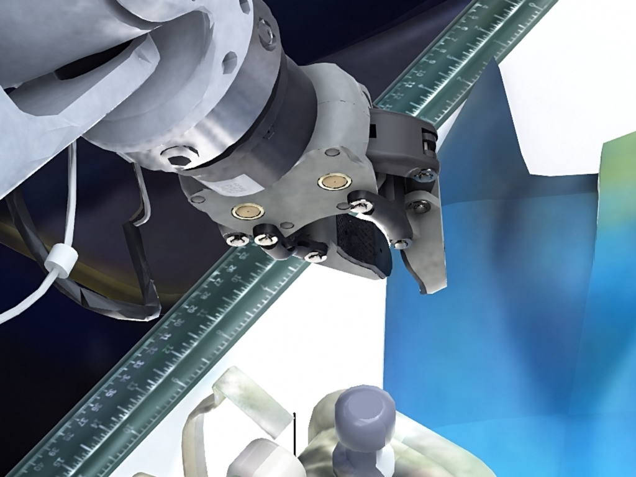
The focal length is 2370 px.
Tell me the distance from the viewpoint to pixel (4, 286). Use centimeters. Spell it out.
One hundred forty-two centimetres

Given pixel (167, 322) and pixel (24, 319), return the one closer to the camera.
Pixel (167, 322)

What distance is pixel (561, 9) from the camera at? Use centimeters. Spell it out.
One hundred twenty-one centimetres

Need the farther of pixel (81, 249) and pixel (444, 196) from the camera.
Pixel (81, 249)

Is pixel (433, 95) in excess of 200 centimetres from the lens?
No

